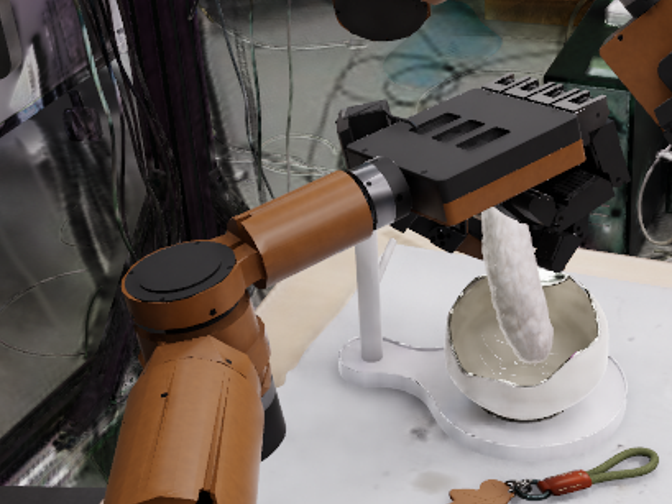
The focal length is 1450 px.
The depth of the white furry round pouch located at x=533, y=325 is 43.1 inches.
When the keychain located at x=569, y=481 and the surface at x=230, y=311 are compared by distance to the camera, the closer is the surface at x=230, y=311.
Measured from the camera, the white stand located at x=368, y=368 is 50.5 inches away.
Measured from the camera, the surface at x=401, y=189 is 38.2 inches away.
